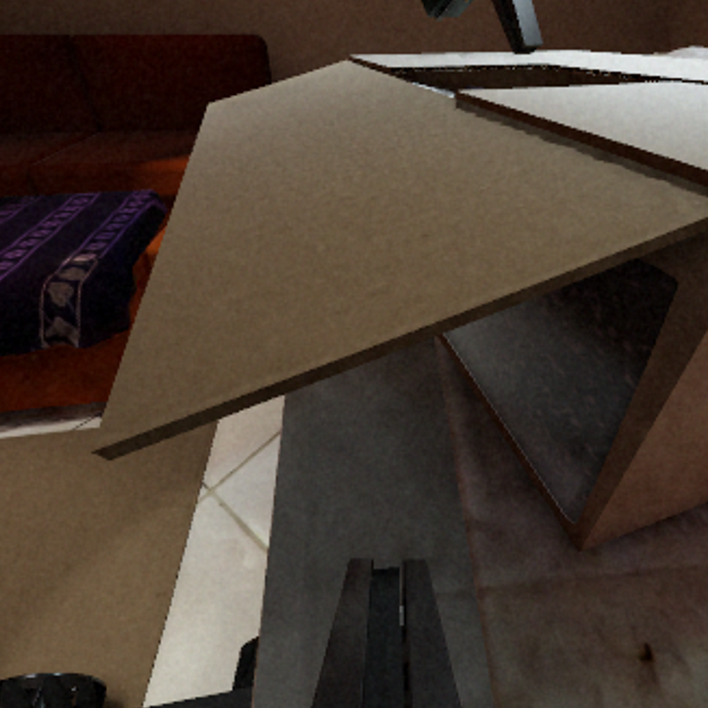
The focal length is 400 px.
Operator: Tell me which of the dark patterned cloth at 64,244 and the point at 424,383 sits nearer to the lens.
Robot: point at 424,383
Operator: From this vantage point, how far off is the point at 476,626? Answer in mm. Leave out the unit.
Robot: 142
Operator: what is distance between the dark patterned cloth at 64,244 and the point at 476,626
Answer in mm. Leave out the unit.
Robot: 1318
